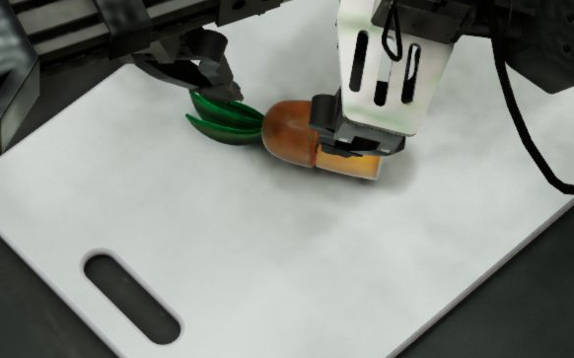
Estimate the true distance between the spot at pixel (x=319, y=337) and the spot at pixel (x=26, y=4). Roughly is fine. 38 cm.
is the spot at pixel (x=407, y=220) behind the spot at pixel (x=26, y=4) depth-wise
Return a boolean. True
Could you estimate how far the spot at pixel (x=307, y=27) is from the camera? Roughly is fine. 148 cm.
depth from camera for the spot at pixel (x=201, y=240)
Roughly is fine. 139 cm.
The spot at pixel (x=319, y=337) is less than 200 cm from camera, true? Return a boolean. True
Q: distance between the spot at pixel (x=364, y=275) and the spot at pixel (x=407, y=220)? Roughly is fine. 5 cm.
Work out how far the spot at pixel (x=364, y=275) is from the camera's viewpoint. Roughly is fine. 138 cm.
